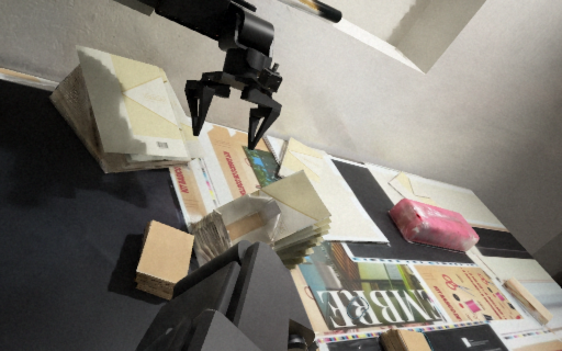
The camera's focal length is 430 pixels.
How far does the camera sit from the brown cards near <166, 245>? 64 cm
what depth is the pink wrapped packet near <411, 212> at 118 cm
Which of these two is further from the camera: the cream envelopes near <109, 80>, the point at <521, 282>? the point at <521, 282>
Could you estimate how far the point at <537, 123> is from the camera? 173 cm
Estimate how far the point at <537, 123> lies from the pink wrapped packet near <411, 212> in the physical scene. 92 cm
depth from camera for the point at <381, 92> 125 cm
